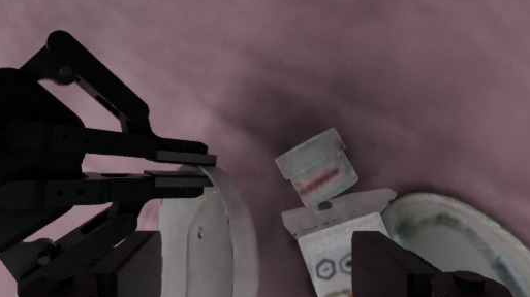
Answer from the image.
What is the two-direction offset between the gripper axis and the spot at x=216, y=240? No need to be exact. Left: 0.02 meters, down: 0.03 meters.
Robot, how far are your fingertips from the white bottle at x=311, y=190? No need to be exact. 0.18 meters.
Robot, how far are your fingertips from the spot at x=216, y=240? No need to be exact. 0.13 meters.
